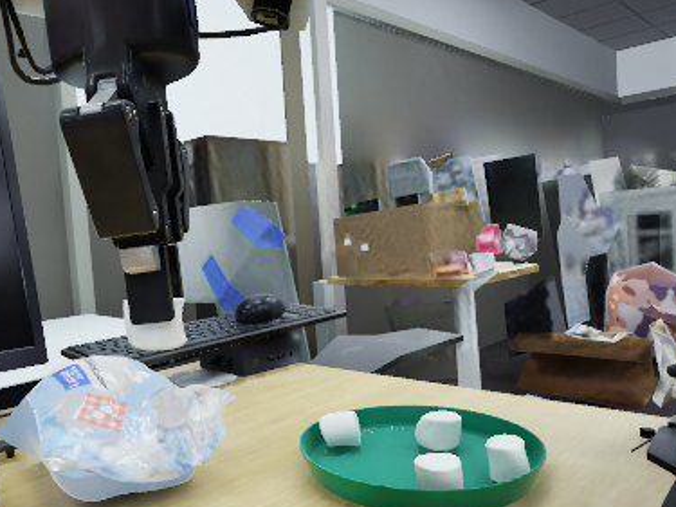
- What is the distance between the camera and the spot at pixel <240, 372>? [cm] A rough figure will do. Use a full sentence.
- From where the picture was taken, the spot at pixel <240, 372> is about 78 centimetres away.
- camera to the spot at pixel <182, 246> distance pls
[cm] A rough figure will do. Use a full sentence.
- The camera sees the spot at pixel <182, 246> at a depth of 128 centimetres.
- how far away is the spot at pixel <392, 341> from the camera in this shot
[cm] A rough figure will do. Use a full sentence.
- From the lens, the spot at pixel <392, 341> is about 125 centimetres away.
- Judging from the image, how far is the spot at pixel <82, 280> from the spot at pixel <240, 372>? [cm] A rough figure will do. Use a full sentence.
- In the real scene, the spot at pixel <82, 280> and the spot at pixel <240, 372> are separated by 140 centimetres, point to point.
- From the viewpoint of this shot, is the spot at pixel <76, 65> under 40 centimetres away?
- Yes
